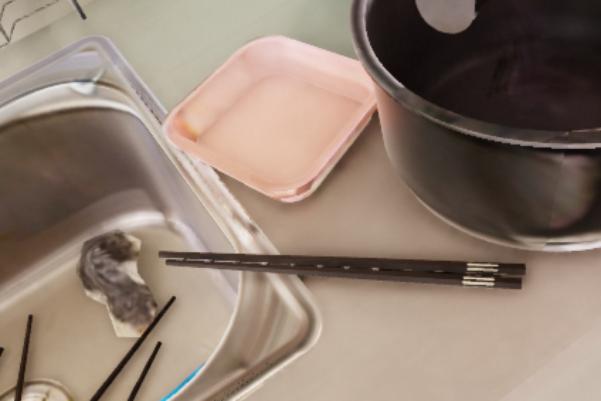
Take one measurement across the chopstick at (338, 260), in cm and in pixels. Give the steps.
Actual span ≈ 24.0 cm
Edges: (159, 253), (525, 269)
Span in pixels = √((525 - 159)² + (269 - 253)²) = 366 px
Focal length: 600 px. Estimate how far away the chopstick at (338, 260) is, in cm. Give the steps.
Depth = focal length · actual span / span in pixels = 600 · 24.0 / 366 = 39.3 cm
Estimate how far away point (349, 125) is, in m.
0.421
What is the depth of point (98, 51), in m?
0.587
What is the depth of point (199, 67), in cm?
54.3
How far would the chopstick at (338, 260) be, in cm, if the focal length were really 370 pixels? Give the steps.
Depth = focal length · actual span / span in pixels = 370 · 24.0 / 366 = 24.3 cm
